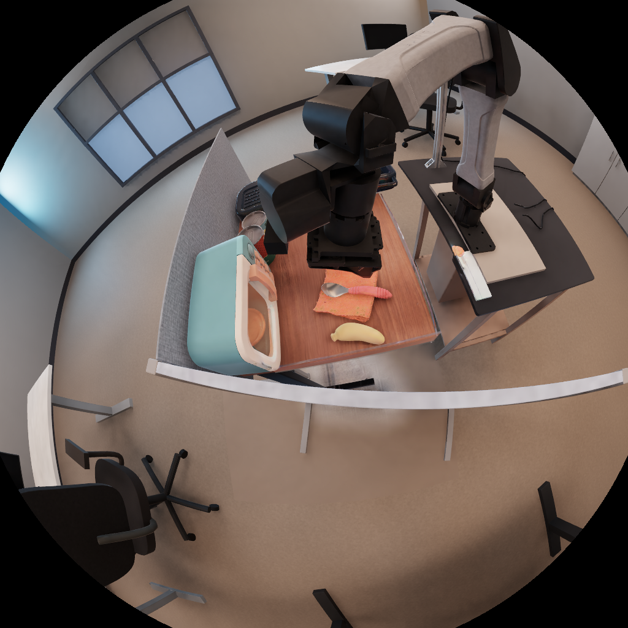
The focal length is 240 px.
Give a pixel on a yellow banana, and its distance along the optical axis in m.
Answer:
(346, 329), 0.403 m

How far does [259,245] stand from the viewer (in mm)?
475

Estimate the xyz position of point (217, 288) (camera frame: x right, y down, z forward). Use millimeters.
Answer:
(-151, -40, 349)

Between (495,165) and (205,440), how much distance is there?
182.5cm

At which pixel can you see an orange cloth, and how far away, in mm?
[357, 309], 435 mm

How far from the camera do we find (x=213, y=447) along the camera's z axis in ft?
3.584

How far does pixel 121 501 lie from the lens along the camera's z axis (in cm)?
49.7

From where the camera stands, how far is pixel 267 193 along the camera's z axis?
7.00 inches

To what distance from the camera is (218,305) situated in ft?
1.100

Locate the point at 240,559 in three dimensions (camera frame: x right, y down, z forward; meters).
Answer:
(-0.421, 1.396, 0.782)

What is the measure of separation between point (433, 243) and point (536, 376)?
3.227 feet

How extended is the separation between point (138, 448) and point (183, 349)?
163.1 cm

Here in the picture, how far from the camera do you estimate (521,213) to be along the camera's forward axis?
0.440m

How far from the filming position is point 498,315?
0.850 m

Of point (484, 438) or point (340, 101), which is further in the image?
point (484, 438)

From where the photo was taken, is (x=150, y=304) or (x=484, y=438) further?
(x=150, y=304)

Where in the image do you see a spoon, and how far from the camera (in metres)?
[337,291], 0.460 metres

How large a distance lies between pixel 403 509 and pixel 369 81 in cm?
132.9

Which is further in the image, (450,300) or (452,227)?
(450,300)

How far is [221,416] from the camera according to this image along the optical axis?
115.5 centimetres
